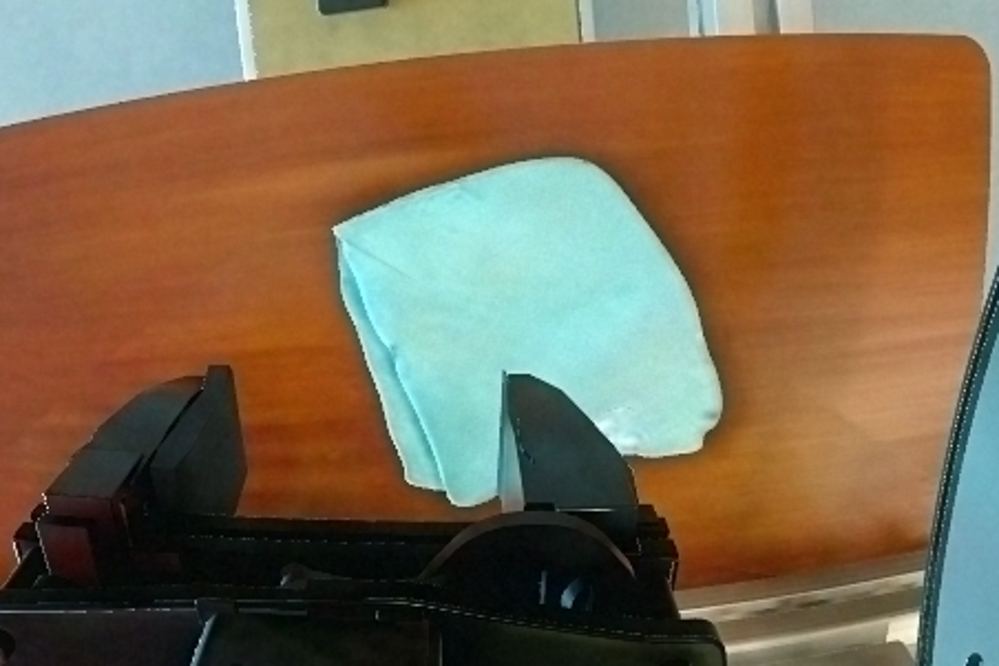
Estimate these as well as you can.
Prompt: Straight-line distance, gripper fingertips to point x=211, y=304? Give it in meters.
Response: 0.134

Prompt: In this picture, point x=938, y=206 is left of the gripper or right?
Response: right

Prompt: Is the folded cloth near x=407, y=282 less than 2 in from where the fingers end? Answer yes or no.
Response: No

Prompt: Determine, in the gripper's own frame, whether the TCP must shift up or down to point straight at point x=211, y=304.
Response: down

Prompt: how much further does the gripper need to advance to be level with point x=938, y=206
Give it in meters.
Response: 0.107

